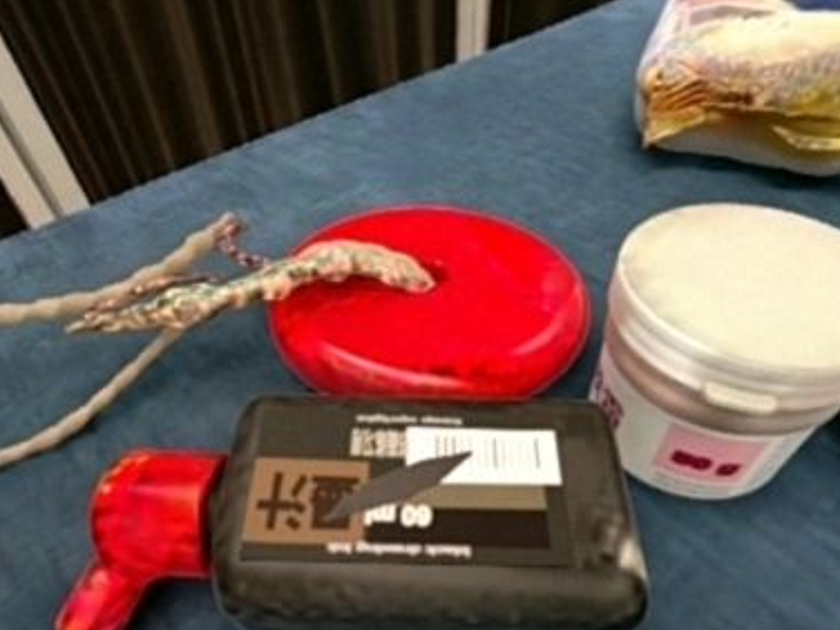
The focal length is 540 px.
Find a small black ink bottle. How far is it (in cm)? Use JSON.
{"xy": [472, 577], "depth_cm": 8.7}
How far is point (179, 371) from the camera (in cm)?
16.5
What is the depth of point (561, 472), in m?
0.096
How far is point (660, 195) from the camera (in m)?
0.216
